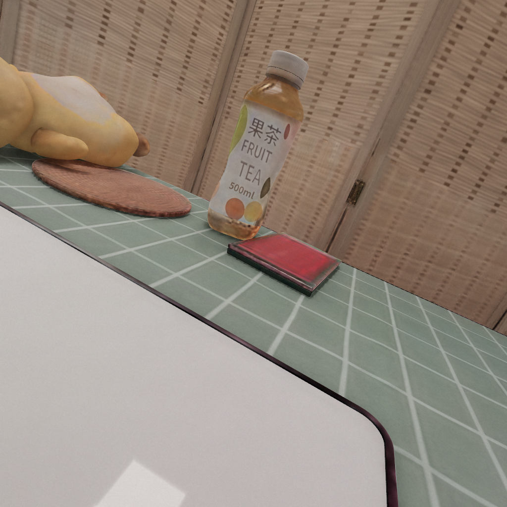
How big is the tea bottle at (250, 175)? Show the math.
Physical size ≈ 15.1 cm
Opposite edges: (230, 236), (282, 81)
Size in the image = √((282 - 230)² + (236 - 81)²) = 163 px
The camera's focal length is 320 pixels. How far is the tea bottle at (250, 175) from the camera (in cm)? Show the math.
Depth = focal length · physical size / size in the image = 320 · 15.1 / 163 = 29.6 cm
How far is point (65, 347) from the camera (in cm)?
11.3
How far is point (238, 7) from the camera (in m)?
0.845
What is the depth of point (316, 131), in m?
0.729
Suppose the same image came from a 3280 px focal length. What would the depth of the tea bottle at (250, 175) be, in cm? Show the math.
Depth = focal length · physical size / size in the image = 3280 · 15.1 / 163 = 303.9 cm
